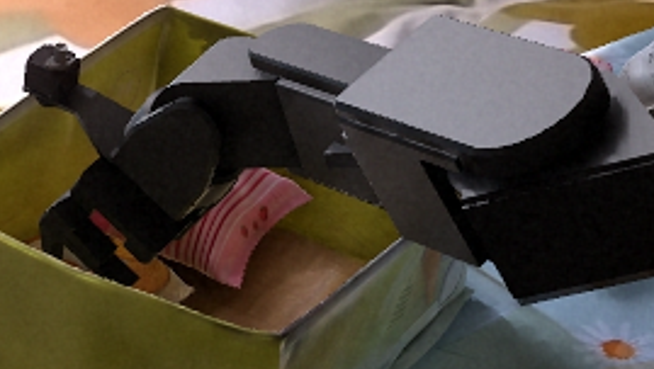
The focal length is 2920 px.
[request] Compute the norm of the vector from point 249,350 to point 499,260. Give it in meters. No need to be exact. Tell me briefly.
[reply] Roughly 0.3 metres.
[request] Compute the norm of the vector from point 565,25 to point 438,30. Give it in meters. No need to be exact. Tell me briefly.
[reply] Roughly 1.1 metres.
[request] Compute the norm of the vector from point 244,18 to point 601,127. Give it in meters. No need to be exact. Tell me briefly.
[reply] Roughly 1.3 metres.
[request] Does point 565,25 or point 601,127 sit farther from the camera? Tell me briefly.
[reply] Farther: point 565,25
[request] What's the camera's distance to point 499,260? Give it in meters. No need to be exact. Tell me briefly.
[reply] Estimated at 1.4 metres.
